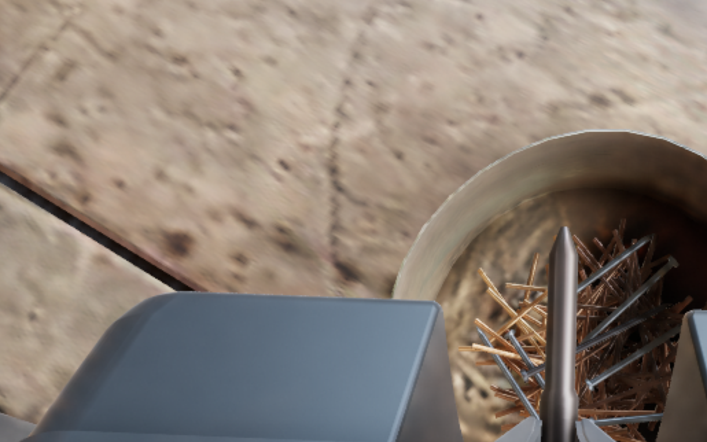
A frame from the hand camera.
- Report the depth difference of the spot at x=677, y=66 with respect to the grey metal punch at x=562, y=428. In cm, please. Tell me briefly.
- Just about 10.8 cm.
- Please tell me whether the spot at x=577, y=389 or the spot at x=144, y=235 is farther from the camera. Tell me briefly.
- The spot at x=144, y=235 is further.
- If you measured straight from the grey metal punch at x=562, y=428 to the spot at x=335, y=110 with a ruler, what would you get in cm? Tell me briefly.
- I get 16.1 cm.
- What distance is the spot at x=612, y=76 from the camera at in cm? Tell me briefly.
- The camera is 26.5 cm from the spot at x=612, y=76.
- Let me know whether the spot at x=24, y=353 is farther from the camera than 18 cm. Return a boolean.
- True
